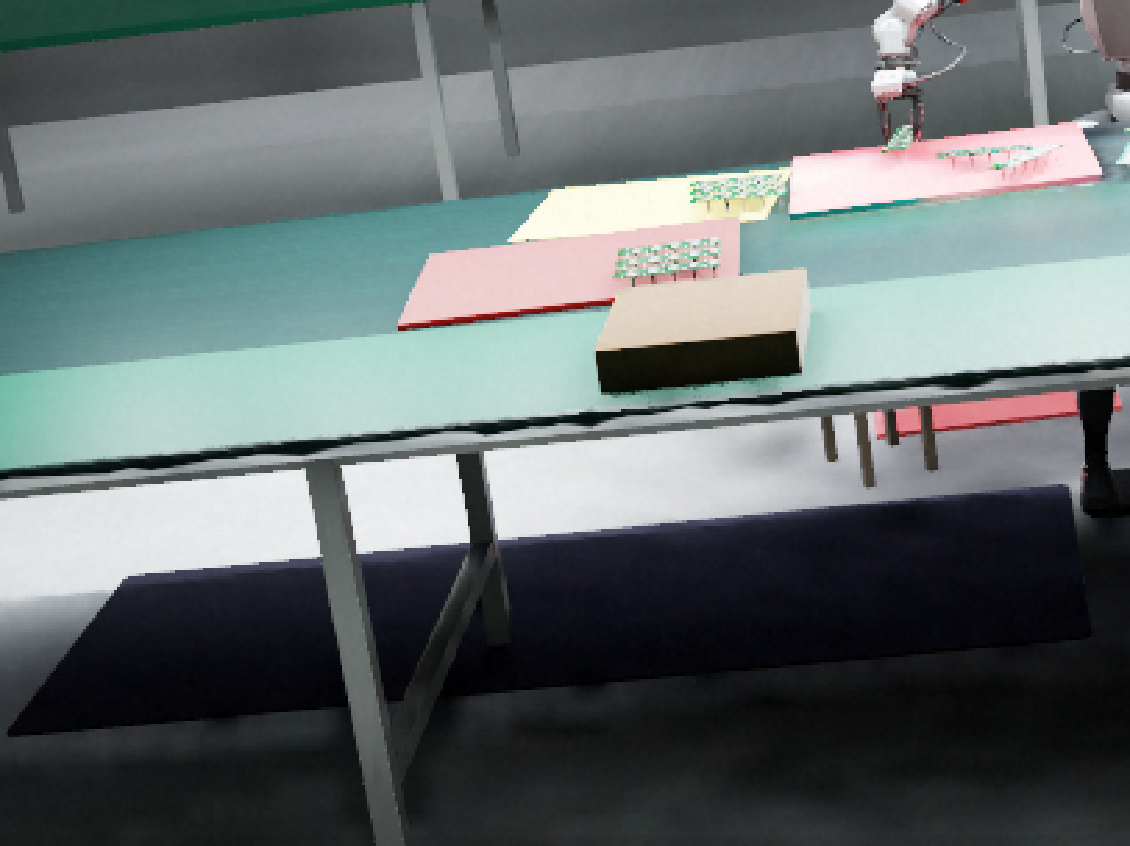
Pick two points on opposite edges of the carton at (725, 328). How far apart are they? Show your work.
True size: about 28.0 cm
Opposite edges: (598, 342), (809, 320)
Size in pixels = sqrt((809 - 598)^2 + (342 - 320)^2) = 212 px
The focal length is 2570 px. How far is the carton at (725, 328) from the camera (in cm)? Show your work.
Distance = focal length * true size / size in pixels = 2570 * 28.0 / 212 = 339.4 cm
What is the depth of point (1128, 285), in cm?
345.1
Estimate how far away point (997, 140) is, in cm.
432.2
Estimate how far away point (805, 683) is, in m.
4.10
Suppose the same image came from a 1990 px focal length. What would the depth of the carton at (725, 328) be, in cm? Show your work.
Distance = focal length * true size / size in pixels = 1990 * 28.0 / 212 = 262.8 cm
